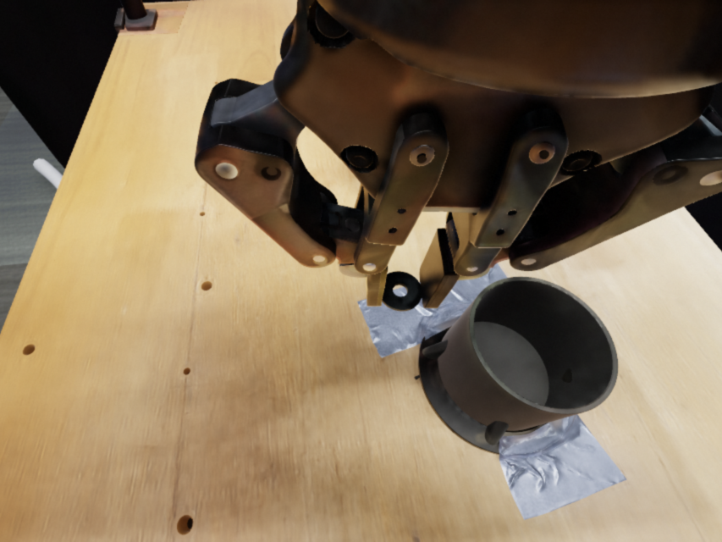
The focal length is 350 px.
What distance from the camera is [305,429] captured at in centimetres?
22.9

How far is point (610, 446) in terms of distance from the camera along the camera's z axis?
0.783 feet

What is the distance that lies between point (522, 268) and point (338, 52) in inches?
3.96

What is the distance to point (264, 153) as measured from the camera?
8.0 cm

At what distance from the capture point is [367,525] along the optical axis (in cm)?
20.5

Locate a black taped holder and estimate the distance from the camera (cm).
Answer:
(472, 384), 20.6 cm

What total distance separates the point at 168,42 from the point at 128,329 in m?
0.43

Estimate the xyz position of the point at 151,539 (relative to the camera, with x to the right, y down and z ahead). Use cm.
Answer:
(-12.0, 15.3, 19.3)

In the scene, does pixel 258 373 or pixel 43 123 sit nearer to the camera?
pixel 258 373

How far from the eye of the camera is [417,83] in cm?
6.8

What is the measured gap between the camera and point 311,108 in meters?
0.07

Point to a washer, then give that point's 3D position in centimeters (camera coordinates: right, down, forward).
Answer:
(391, 282), at (1.4, 0.6, 17.5)

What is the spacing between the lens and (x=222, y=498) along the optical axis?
0.21 m

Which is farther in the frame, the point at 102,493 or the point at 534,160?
the point at 102,493

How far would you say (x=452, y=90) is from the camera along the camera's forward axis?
7.0 cm

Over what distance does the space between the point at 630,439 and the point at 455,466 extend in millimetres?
117

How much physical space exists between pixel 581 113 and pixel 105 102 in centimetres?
49.8

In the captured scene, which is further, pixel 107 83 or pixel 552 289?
pixel 107 83

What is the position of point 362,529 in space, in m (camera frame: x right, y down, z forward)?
(0.000, 0.150, 0.204)
